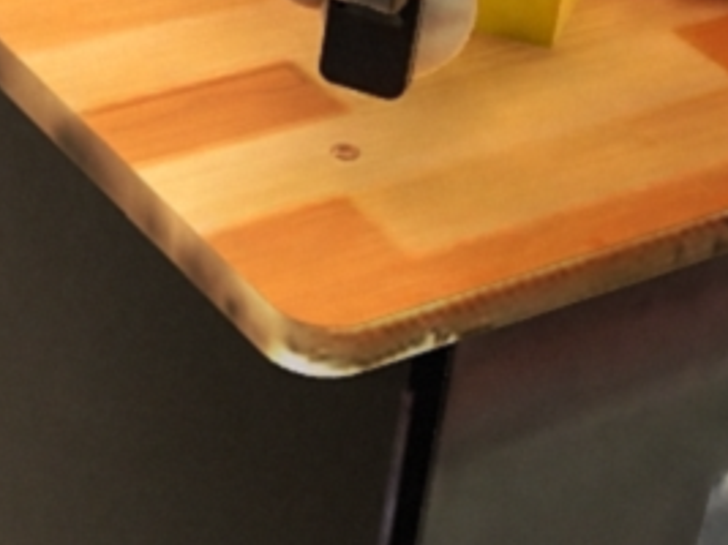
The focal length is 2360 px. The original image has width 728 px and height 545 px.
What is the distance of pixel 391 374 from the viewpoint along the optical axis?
58.7 cm

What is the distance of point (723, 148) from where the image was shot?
24.15 inches

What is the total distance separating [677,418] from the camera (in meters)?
0.66

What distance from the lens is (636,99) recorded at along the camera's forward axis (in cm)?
62.9

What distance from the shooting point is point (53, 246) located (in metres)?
0.73

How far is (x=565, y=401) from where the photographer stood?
24.60 inches

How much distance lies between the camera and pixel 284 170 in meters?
0.58

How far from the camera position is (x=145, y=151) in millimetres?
580

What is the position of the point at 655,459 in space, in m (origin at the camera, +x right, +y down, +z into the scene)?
(0.081, 0.052, 0.665)

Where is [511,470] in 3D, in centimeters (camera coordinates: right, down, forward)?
(3.9, 5.2, 62.7)

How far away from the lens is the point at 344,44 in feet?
1.82

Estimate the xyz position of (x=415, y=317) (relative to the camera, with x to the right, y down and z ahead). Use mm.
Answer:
(12, 10, 542)

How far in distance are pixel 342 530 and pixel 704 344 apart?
0.365ft

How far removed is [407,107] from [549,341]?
0.07 m
